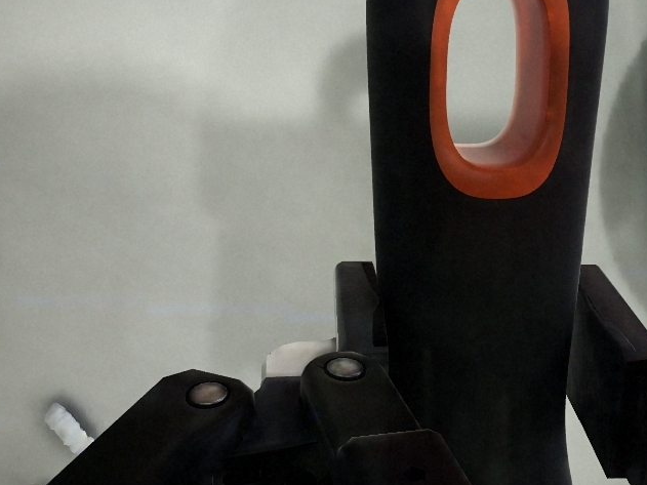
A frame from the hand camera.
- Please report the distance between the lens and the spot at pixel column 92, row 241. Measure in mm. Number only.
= 341
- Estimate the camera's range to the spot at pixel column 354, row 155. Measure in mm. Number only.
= 328
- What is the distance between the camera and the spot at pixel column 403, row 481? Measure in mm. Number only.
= 93
